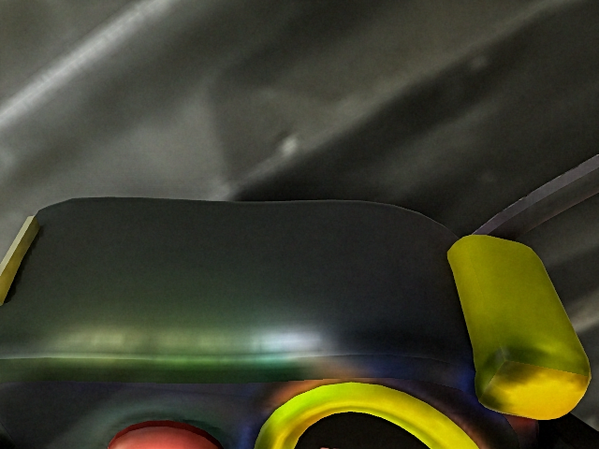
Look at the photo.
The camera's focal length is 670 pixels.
> Work out which of point (96, 314) and point (268, 126) is closer to the camera.
point (96, 314)
> What distance separates point (247, 215) from the camera?
approx. 3.8 inches
> the depth at point (431, 386)?
approx. 3.0 inches
> How far does the camera sit from point (296, 139)?
approx. 4.6 inches
> How far is point (503, 63) from where the picture was taken?
approx. 4.3 inches
> Determine whether point (91, 117) is positioned at a distance of less than 3.4 inches from the camera.
nope
> I want to know how far point (503, 63) is from point (431, 386).
approx. 2.3 inches
